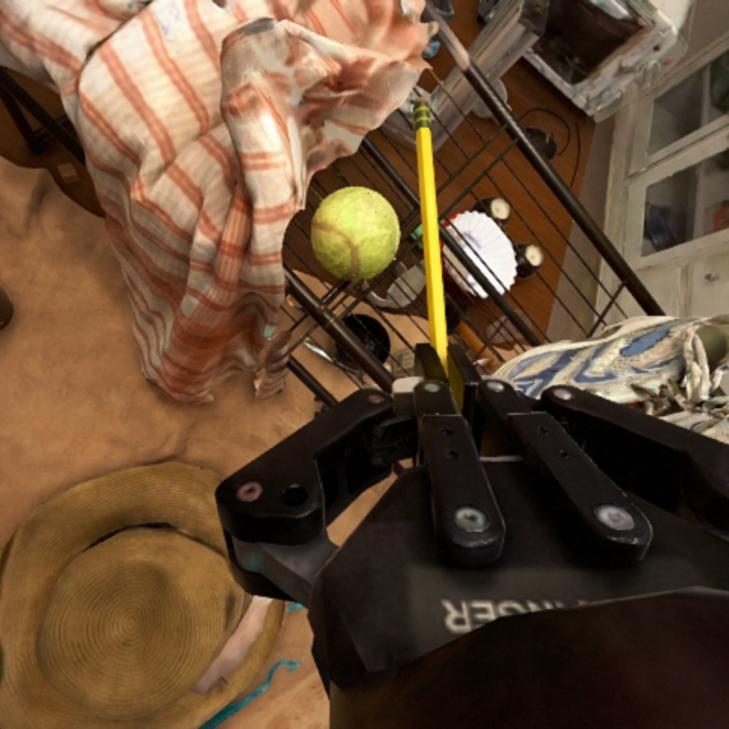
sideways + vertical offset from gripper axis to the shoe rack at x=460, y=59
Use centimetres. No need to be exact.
7 right, then 17 up

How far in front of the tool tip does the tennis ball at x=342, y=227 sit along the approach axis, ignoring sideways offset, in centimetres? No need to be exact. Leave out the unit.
12

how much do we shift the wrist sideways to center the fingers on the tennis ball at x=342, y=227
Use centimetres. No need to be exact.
4 left

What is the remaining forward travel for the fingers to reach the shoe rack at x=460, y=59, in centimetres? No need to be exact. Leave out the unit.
31

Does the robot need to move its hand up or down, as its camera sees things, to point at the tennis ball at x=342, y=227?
up

